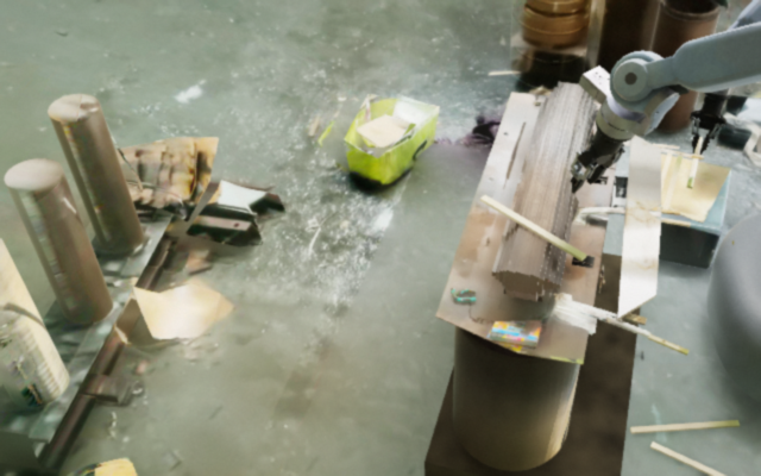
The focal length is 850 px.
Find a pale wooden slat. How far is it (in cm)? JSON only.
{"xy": [504, 208], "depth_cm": 163.3}
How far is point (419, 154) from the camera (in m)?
2.801
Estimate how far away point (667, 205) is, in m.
2.330
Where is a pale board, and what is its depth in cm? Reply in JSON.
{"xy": [649, 161], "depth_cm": 185.0}
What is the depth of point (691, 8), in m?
2.714
